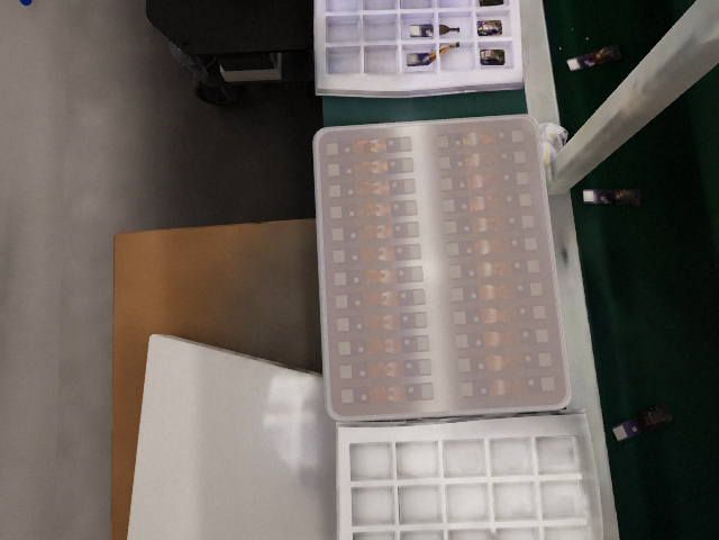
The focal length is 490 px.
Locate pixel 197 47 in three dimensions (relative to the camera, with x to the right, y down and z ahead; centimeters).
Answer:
(-39.3, -53.8, 119.7)

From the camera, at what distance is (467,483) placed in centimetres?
63.4

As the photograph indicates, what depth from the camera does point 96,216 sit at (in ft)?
5.108

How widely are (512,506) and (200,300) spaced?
0.655 metres

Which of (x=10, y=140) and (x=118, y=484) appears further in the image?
(x=10, y=140)

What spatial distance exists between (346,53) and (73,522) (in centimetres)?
147.2

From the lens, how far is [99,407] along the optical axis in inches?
57.64

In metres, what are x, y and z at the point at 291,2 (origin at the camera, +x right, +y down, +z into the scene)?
(-0.166, -0.653, 1.209)

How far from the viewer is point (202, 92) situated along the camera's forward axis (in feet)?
4.963

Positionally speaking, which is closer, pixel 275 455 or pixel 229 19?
pixel 275 455

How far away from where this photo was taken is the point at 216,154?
1.578m

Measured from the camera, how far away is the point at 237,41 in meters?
1.197

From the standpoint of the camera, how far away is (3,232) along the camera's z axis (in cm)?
155.7

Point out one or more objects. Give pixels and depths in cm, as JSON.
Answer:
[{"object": "translucent tray", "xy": [480, 240], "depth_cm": 66.6}, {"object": "white divided tray", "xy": [356, 37], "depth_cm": 80.4}]

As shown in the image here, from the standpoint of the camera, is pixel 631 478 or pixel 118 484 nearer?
pixel 631 478

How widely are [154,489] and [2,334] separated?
101.2 centimetres

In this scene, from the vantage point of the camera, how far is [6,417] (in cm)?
146.7

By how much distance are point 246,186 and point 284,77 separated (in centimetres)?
37.5
